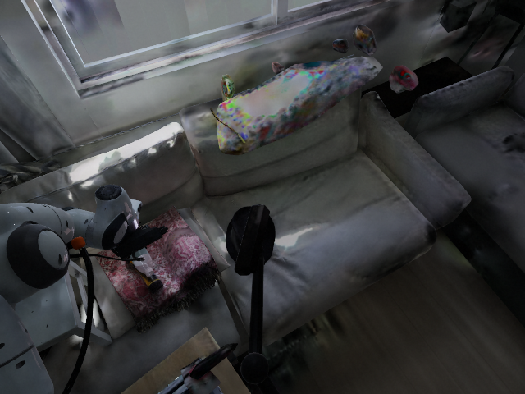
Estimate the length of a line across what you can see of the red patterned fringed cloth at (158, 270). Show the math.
Actual size ~ 35.5 cm
Edge pixels: (119, 296), (202, 242)
Size in pixels = sqrt((202 - 119)**2 + (296 - 242)**2) = 99 px
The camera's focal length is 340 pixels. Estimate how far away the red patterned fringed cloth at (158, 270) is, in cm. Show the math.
Distance = focal length * actual size / size in pixels = 340 * 35.5 / 99 = 121.9 cm
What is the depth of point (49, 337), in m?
0.99
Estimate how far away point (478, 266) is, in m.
1.76
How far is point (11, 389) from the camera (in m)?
0.44
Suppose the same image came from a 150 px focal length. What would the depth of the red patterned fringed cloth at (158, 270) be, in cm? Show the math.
Distance = focal length * actual size / size in pixels = 150 * 35.5 / 99 = 53.8 cm
